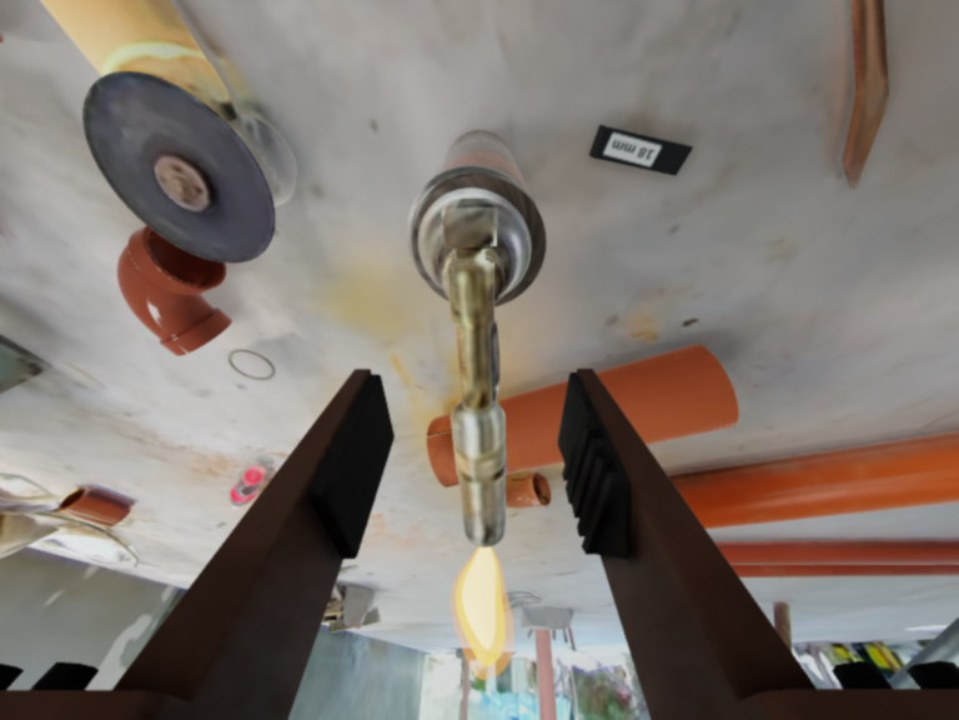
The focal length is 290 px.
What distance separates the small black block at (666, 156) from the camera?
[A] 23.7 inches
[B] 15.0 inches
[C] 9.6 inches
=> C
Lateral shift needed to align the end effector with the point at (686, 358)?
[A] 9.9 inches left
[B] 9.9 inches right
=> B
What's the left-right separation from the fingertips to the small black block at (666, 156)?
[A] 6.1 inches left
[B] 6.1 inches right
=> B
Sideways distance, fingertips to the point at (531, 434)?
[A] 2.7 inches right
[B] 2.7 inches left
=> A
If the hand keeps moving straight where it points, how far until the fingertips are level with the blowtorch at (450, 244)?
[A] 2.5 inches
[B] 1.3 inches
=> B
Which one's nearer to the gripper jaws — the yellow angle grinder at (162, 93) or the orange pipe elbow at (156, 269)?
[A] the yellow angle grinder
[B] the orange pipe elbow
=> A
